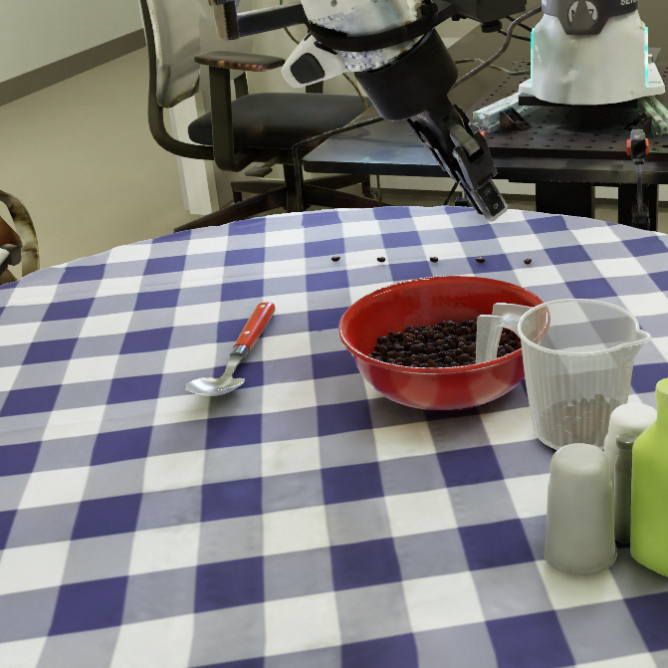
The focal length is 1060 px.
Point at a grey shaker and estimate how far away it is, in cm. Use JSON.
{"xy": [578, 551], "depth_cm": 61.5}
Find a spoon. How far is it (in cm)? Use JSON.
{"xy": [247, 343], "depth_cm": 89.4}
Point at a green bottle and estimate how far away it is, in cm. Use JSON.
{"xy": [664, 447], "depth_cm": 58.5}
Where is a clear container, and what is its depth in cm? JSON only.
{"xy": [586, 362], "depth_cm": 69.7}
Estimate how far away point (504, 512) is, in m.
0.681
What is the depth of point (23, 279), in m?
1.067
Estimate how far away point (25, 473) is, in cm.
74.6
